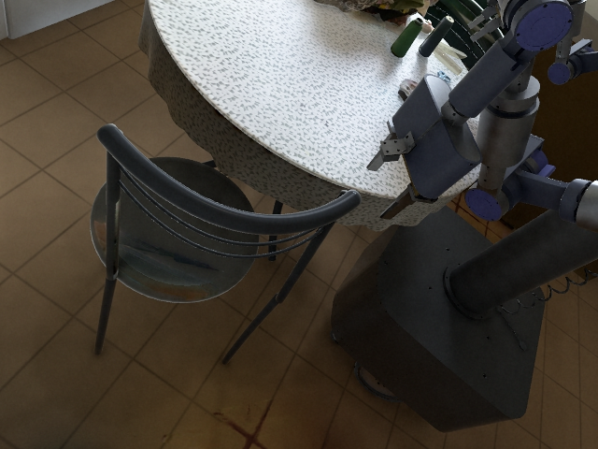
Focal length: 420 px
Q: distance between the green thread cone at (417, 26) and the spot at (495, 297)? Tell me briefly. Around 80 centimeters, point to point.
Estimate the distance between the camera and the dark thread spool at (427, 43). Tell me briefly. Looks like 130 centimeters.
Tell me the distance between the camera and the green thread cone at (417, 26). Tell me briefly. About 118 centimeters from the camera.
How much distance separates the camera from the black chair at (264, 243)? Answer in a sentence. It's about 68 centimeters away.
